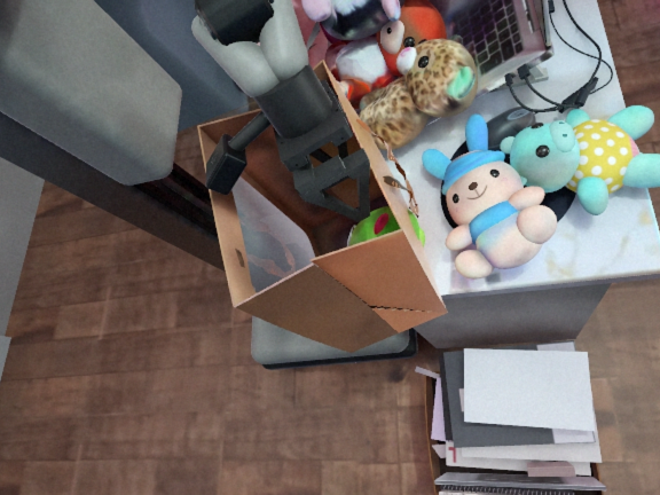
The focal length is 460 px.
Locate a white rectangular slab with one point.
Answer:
(488, 399)

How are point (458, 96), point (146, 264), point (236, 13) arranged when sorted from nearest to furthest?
point (236, 13) < point (458, 96) < point (146, 264)

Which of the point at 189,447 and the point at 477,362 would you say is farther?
the point at 189,447

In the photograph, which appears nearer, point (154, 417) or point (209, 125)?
point (209, 125)

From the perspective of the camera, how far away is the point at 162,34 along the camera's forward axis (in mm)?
1885

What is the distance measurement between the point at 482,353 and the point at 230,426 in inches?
35.08

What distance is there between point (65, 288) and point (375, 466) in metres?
1.48

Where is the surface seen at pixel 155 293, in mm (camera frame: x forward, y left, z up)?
(1829, 664, -178)

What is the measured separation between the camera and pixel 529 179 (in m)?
0.58

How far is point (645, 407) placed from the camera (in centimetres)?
112.1

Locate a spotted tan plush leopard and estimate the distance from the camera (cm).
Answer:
(432, 89), 62.4 cm

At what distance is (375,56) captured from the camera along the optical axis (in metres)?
0.73

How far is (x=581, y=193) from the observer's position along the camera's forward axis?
563mm

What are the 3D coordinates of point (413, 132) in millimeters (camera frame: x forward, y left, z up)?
(695, -126, 174)

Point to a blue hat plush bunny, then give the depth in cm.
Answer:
[484,186], 57.6 cm

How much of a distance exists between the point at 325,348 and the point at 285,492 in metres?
0.47

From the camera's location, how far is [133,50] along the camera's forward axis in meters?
0.64

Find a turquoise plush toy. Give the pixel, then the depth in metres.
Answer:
[581, 157], 0.565 metres

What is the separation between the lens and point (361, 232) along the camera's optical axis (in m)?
0.52

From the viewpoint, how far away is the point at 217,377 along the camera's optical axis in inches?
63.24

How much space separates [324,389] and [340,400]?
0.06 m
